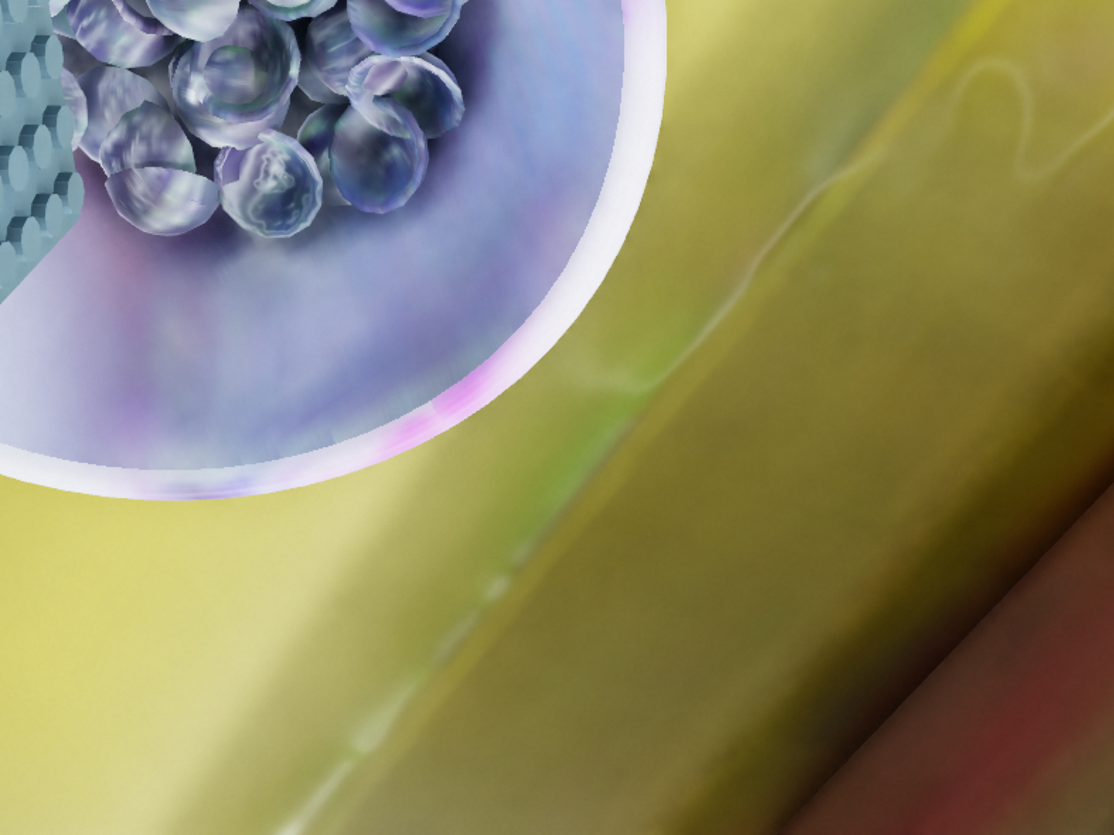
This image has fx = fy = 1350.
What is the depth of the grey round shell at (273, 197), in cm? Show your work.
Real size: about 1.4 cm
Edges: (253, 147), (290, 236)
Apparent size = sqrt((290 - 253)^2 + (236 - 147)^2) = 96 px
Distance = focal length * real size / apparent size = 1350 * 1.4 / 96 = 19.7 cm
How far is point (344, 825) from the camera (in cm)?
25.8
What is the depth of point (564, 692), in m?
0.25
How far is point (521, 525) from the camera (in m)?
0.23
